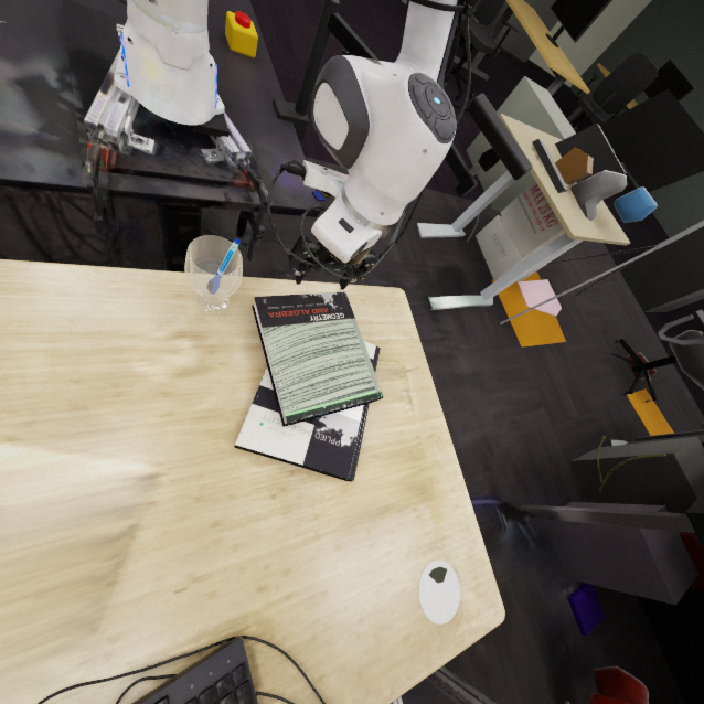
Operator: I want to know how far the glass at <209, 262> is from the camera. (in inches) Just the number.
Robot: 20.8
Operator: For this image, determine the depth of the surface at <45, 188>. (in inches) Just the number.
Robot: 19.9
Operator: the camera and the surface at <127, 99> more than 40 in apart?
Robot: no
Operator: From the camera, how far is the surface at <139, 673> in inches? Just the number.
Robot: 14.3
